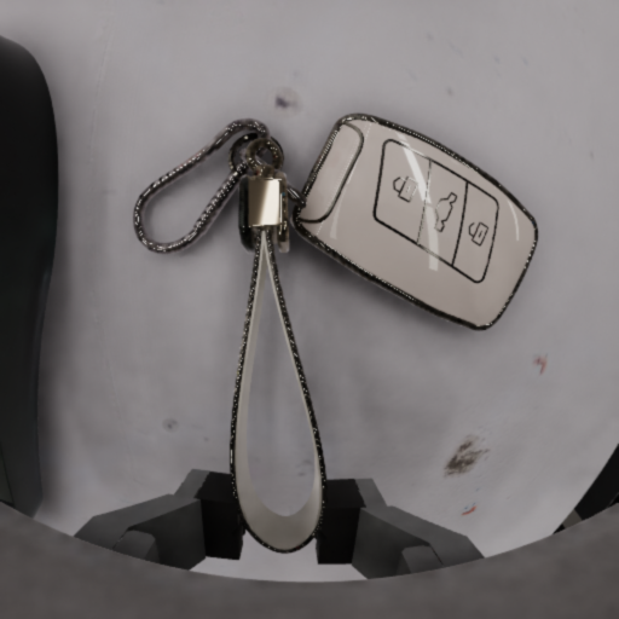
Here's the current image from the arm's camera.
Say which is nearer to the lens: the spot at pixel 231,372 or the white key fob at 417,198.
The white key fob at 417,198.
Say which is nearer to the lens: the spot at pixel 478,235 or the spot at pixel 155,440.
The spot at pixel 478,235.
Say which is nearer to the lens: the spot at pixel 452,435 or the spot at pixel 178,267.
The spot at pixel 178,267.
Give me the depth of the spot at pixel 261,67. (Unit: cm) A rough figure will do.
Approximately 7 centimeters.
Quick one: depth of the spot at pixel 25,319 in cm? A rough figure will do.
Approximately 8 centimeters.
